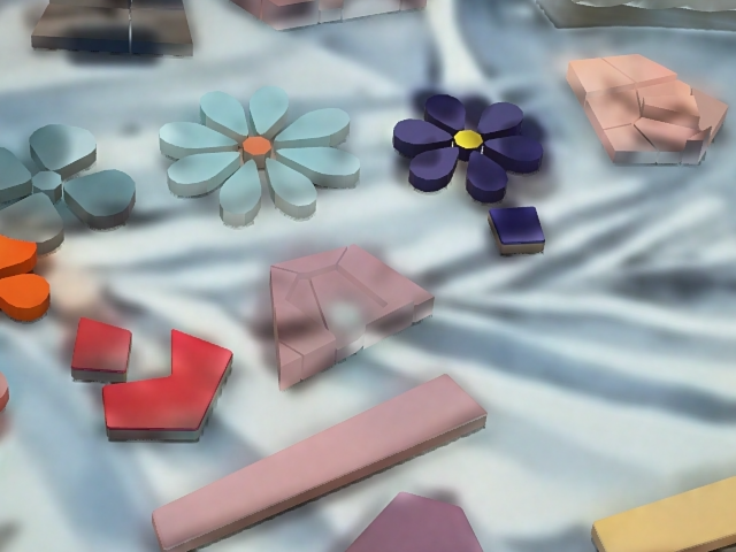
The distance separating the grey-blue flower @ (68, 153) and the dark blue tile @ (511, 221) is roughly 0.096m.
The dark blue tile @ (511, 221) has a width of 0.010m.
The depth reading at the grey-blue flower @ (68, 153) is 0.437m.
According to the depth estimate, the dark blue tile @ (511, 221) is 0.432m from the camera.
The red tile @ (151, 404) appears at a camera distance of 0.387m.
